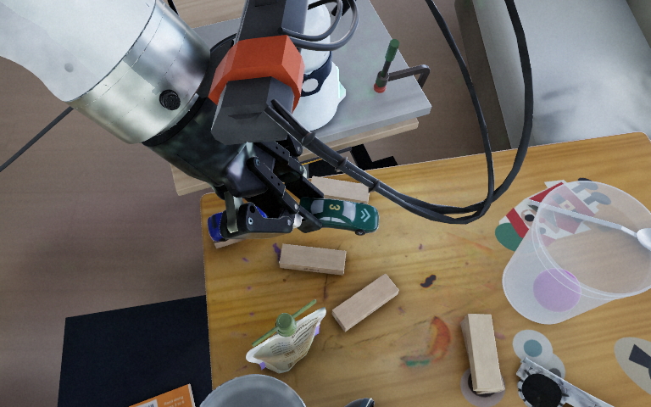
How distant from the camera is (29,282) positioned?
1.58 m

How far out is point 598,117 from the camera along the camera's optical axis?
145.1cm

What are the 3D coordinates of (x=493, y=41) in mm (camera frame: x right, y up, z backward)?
(598, 574, -1701)

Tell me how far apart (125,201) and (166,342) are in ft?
2.80

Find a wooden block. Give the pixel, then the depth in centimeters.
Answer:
[333, 264], 54.9 centimeters

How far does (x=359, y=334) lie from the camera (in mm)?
524

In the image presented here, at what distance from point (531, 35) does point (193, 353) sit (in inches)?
57.58

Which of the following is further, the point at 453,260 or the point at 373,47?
the point at 373,47

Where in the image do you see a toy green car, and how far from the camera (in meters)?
(347,211), 0.439 meters

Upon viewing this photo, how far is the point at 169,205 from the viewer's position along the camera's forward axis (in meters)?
1.74

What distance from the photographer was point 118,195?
1.76 metres

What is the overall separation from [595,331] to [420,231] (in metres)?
0.22

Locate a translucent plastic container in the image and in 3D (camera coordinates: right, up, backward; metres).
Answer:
(542, 291), at (0.211, -0.086, -0.467)

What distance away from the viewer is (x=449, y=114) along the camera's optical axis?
6.463 ft

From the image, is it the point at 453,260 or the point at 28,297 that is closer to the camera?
the point at 453,260

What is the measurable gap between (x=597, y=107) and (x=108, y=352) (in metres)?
1.51

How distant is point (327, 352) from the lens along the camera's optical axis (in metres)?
0.51

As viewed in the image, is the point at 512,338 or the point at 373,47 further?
the point at 373,47

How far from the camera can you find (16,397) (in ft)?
4.61

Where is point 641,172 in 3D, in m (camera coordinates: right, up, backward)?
(0.420, 0.041, -0.636)
